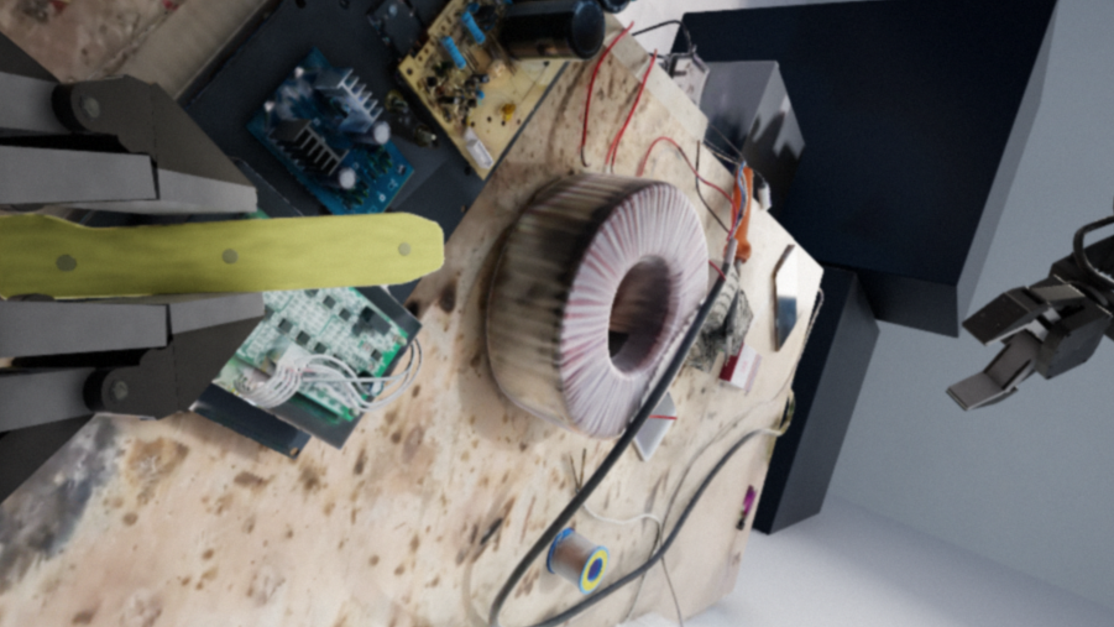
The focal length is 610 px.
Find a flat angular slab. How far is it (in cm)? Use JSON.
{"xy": [783, 322], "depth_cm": 95.6}
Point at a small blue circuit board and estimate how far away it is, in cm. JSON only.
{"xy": [302, 130], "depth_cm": 26.0}
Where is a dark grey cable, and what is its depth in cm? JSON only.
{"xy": [524, 560], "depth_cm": 47.9}
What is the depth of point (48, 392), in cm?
9.7
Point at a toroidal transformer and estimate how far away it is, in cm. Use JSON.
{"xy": [620, 245], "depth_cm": 41.7}
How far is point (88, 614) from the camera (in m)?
0.291
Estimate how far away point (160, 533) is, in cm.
30.8
